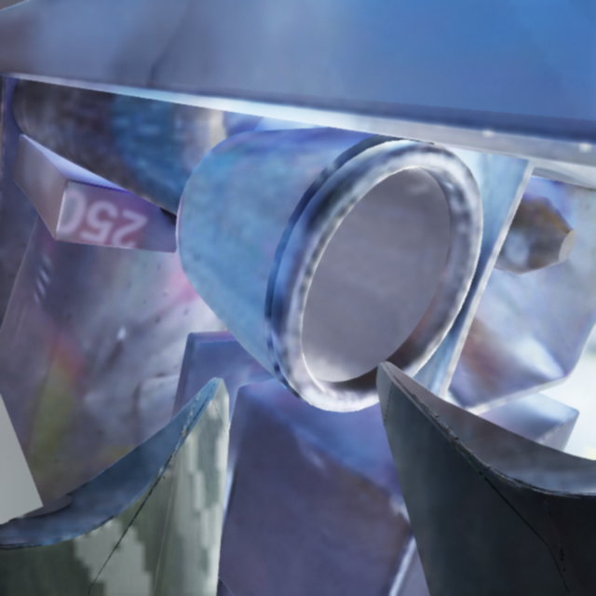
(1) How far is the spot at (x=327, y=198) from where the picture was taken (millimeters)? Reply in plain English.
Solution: It's roughly 157 mm from the lens.
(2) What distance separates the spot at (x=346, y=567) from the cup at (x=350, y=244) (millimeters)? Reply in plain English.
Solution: Somewhere around 170 mm.
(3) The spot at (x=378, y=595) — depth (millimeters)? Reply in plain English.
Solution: It's about 233 mm away.
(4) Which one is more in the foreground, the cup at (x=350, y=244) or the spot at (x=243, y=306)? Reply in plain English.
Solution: It looks like the spot at (x=243, y=306) is nearer.
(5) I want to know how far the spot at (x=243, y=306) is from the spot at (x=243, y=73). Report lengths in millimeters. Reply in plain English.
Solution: approx 80 mm
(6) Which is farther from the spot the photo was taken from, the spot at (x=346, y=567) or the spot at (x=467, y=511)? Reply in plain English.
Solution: The spot at (x=346, y=567) is further away.
